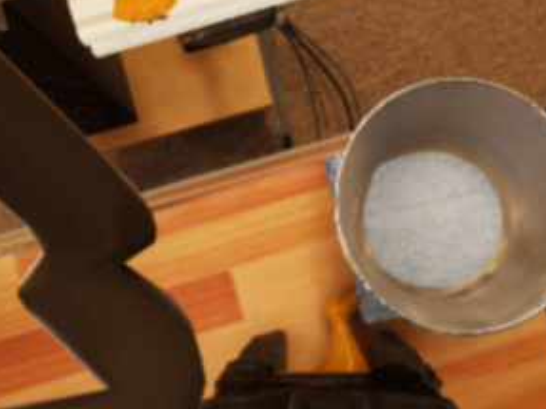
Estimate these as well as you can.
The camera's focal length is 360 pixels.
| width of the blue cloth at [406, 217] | 0.08 m |
